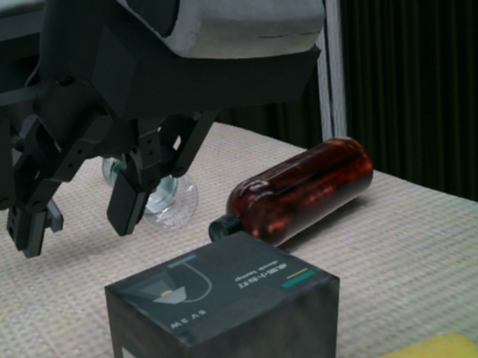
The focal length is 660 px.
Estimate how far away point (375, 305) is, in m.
0.49
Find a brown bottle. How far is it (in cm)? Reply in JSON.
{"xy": [310, 173], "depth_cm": 60.3}
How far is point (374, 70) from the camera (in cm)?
111.1
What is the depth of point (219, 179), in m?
0.80
